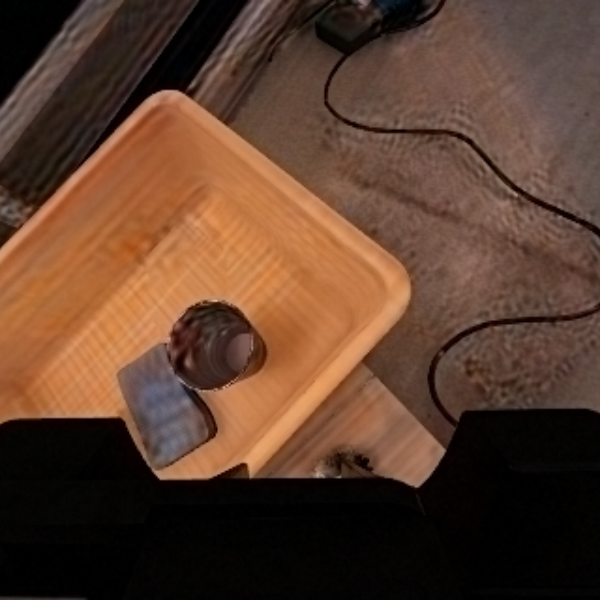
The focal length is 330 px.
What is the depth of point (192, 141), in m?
0.340
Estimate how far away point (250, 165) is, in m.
0.271
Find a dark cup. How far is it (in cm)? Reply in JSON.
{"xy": [231, 344], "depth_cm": 36.2}
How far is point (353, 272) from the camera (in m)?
0.264
